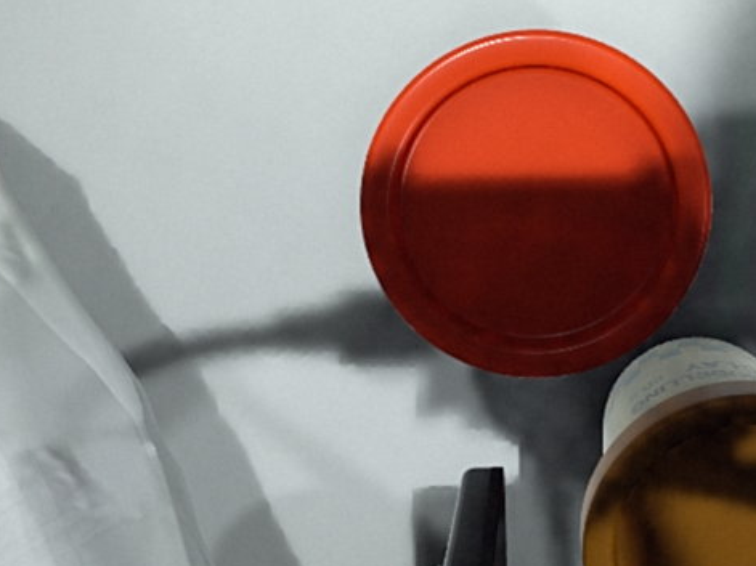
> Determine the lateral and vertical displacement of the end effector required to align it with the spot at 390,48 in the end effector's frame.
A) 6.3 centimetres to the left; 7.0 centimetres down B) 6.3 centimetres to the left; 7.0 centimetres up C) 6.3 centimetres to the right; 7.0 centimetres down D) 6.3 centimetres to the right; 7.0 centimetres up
B
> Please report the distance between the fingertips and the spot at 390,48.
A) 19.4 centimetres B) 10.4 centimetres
B
